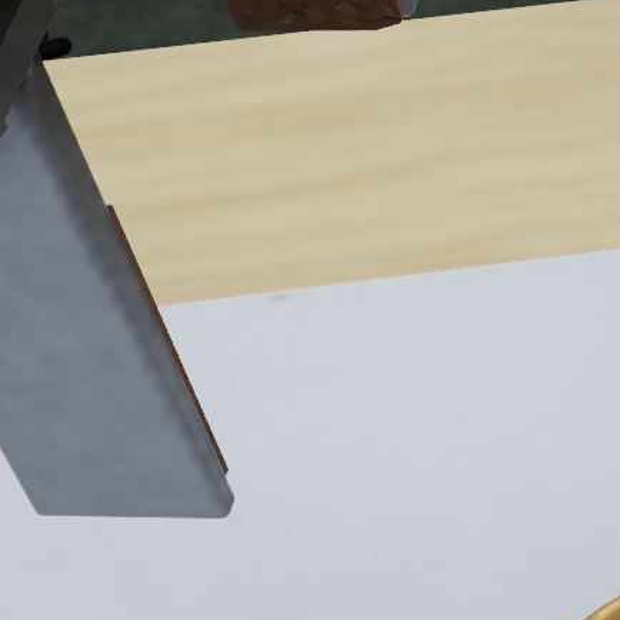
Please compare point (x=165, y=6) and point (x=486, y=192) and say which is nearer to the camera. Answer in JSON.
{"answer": "point (x=486, y=192)"}
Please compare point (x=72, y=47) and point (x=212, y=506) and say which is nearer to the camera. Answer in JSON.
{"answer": "point (x=212, y=506)"}
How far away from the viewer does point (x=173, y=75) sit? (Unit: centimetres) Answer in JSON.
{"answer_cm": 76}
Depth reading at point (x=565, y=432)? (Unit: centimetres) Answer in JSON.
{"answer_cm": 66}
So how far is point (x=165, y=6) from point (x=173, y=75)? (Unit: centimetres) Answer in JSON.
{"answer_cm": 104}
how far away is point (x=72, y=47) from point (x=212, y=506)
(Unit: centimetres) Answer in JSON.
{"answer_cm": 136}
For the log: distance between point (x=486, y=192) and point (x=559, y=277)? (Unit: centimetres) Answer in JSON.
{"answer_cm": 5}
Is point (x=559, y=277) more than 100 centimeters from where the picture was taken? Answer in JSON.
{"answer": false}
